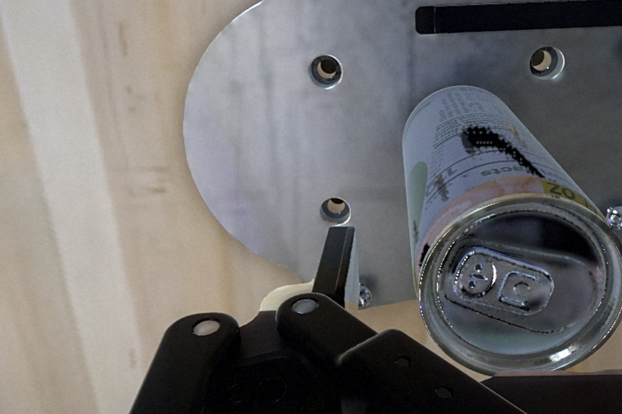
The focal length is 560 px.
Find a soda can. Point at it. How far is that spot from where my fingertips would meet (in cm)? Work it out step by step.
Where the fingertips would meet: at (501, 232), depth ≈ 16.7 cm
Soda can: at (482, 172), depth ≈ 14.6 cm
Forward = object depth − fingertip depth = 14.6 − 16.7 = -2.1 cm
Right of the fingertips ≈ -1.0 cm
Down from the fingertips ≈ -1.8 cm
Straight-line distance = √(forward² + right² + down²) = √((-2.1)² + (-1.0)² + (-1.8)²) = 2.9 cm
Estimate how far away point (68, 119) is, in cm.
28.3
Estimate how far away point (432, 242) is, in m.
0.14
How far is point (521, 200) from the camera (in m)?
0.13
